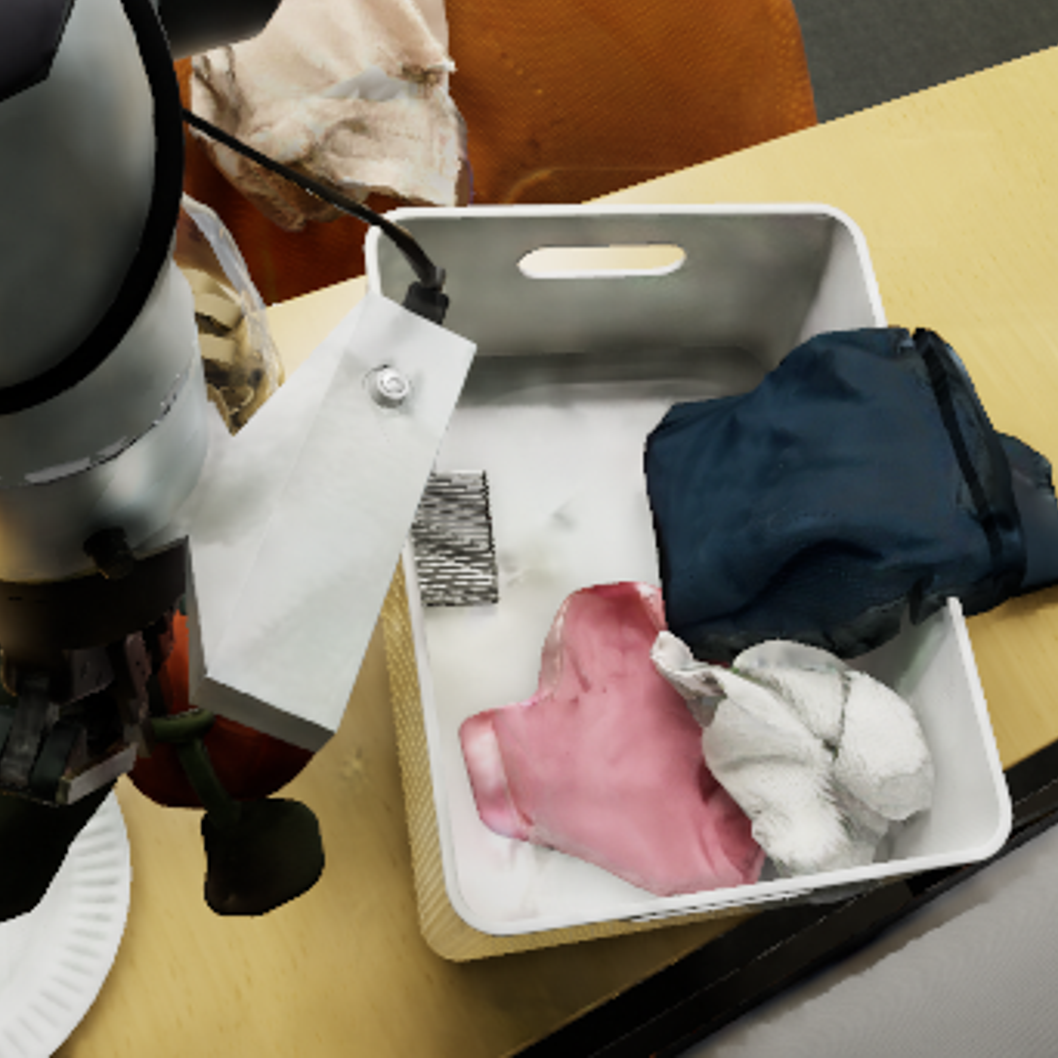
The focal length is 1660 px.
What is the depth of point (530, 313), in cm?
100.5
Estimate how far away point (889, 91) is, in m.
2.228
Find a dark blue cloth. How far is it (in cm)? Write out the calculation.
Position in the image: (941, 505)
Edges: (656, 558), (1008, 436)
Apparent size = sqrt((1008 - 656)^2 + (558 - 436)^2) = 373 px
Physical size: about 21.3 cm
Distance = focal length * physical size / apparent size = 1660 * 21.3 / 373 = 94.8 cm
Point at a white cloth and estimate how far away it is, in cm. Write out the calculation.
Position in the image: (808, 793)
Edges: (717, 780), (872, 680)
Apparent size = sqrt((872 - 717)^2 + (780 - 680)^2) = 184 px
Physical size: about 10.1 cm
Distance = focal length * physical size / apparent size = 1660 * 10.1 / 184 = 91.1 cm
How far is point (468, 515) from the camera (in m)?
0.990
